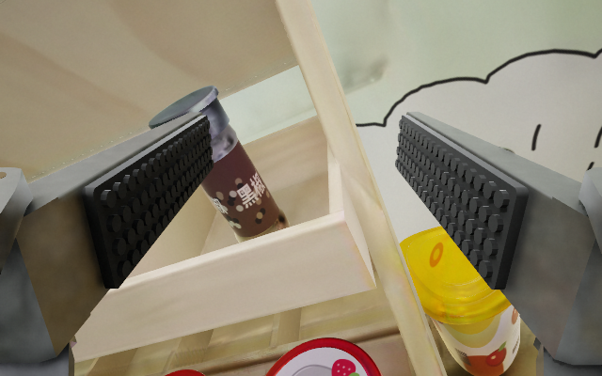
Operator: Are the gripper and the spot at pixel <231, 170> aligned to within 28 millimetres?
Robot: no
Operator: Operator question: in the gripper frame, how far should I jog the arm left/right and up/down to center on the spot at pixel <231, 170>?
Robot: 42 millimetres left, 34 millimetres down
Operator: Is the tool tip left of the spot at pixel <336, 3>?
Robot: yes
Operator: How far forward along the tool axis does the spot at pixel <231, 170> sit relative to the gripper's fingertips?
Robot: 63 millimetres
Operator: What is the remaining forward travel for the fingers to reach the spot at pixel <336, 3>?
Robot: 218 millimetres
